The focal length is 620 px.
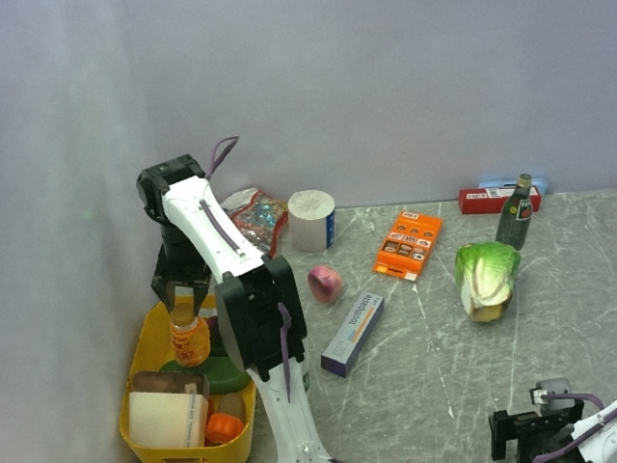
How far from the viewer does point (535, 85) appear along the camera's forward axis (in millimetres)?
1370

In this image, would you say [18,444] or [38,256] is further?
[38,256]

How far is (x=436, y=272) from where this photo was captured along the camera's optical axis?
1.351m

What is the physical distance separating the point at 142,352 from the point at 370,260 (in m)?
0.548

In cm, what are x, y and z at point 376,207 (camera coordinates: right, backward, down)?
(16.9, -152.8, -5.9)

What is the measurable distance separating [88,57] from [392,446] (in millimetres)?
794

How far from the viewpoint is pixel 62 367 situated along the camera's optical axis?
739 mm

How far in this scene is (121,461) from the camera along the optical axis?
3.152 feet

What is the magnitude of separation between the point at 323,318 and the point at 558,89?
73.7cm

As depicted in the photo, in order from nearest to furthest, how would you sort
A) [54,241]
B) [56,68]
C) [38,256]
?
[38,256], [54,241], [56,68]

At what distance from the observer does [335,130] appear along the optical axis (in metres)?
1.404

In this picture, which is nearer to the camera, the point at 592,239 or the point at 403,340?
the point at 403,340

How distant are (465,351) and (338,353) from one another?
25.0 cm

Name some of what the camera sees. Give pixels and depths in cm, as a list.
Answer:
- orange box (414, 229): 142.5 cm
- glass bottle (518, 223): 133.1 cm
- toilet paper roll (313, 231): 136.4 cm
- green leafy vegetable (482, 295): 117.0 cm

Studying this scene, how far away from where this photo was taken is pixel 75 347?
0.790 m

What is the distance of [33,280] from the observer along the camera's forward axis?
672 mm

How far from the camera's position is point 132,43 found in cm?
123.9

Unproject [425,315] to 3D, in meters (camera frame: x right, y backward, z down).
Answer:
(0.239, -1.257, 0.172)
